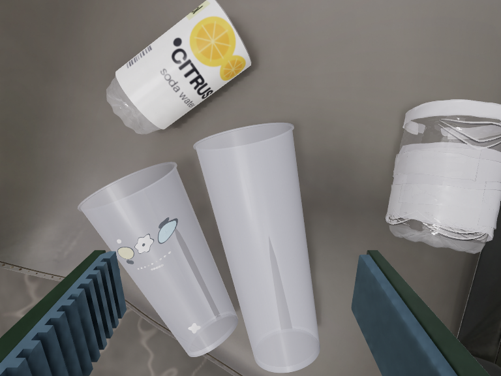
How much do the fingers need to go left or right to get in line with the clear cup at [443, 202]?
Looks like 129mm to the right.
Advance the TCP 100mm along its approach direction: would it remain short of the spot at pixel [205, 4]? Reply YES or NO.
YES
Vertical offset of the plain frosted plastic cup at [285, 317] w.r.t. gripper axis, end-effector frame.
Shift 88mm down to line up.
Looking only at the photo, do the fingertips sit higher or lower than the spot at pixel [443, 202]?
The fingertips are lower in the photo.
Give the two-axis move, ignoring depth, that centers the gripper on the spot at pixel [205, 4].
Translate 30mm to the left and 125mm up.
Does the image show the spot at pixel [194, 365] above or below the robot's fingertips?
In the image, the spot at pixel [194, 365] is below the robot's fingertips.
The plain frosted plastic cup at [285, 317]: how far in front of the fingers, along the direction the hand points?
It's 74mm.
